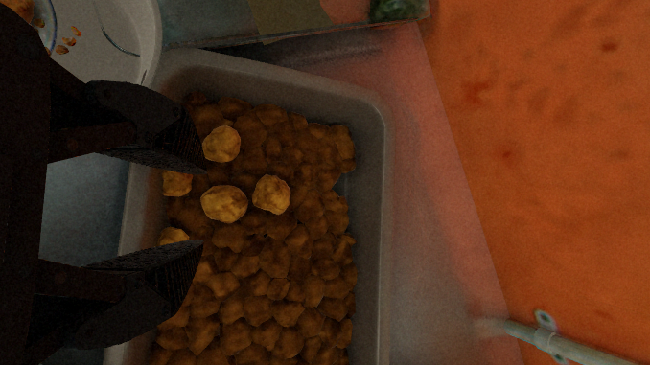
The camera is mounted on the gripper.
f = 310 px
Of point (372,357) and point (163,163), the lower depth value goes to point (163,163).
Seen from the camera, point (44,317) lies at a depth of 9.1 centimeters.
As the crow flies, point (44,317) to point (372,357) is 23.6 centimeters.
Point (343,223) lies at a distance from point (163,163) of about 17.1 centimeters.
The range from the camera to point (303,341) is 26.9 centimeters.
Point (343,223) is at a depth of 28.7 centimeters.
